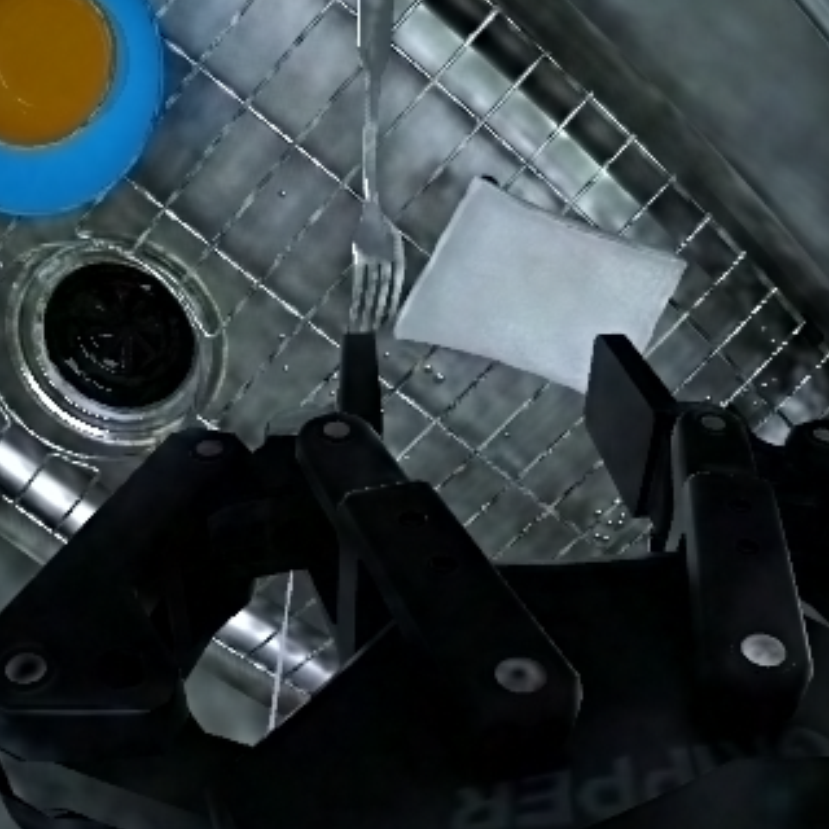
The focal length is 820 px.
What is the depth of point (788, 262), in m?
0.366
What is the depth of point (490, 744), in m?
0.065
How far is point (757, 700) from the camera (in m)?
0.064
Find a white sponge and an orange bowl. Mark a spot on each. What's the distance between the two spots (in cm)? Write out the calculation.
White sponge: at (558, 281), depth ≈ 34.0 cm
Orange bowl: at (42, 66), depth ≈ 33.0 cm
Difference across the image ≈ 24.1 cm
Depth difference = 34.0 − 33.0 = 1.0 cm
Total distance = √(difference across the image² + depth difference²) = √(24.1² + 1.0²) = 24.1 cm
